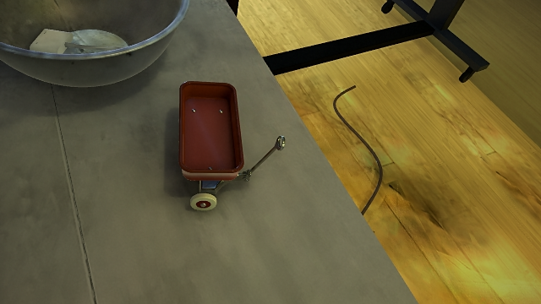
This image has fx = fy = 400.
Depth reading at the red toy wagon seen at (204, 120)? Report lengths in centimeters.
35 cm, roughly.
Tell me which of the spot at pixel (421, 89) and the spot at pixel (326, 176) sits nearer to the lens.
Looks like the spot at pixel (326, 176).
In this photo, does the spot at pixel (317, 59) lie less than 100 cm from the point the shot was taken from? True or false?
False.
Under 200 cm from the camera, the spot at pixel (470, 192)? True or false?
True.
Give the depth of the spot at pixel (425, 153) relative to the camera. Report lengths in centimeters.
The depth is 150 cm.
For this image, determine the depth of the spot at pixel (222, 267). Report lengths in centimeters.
Depth: 30 cm.
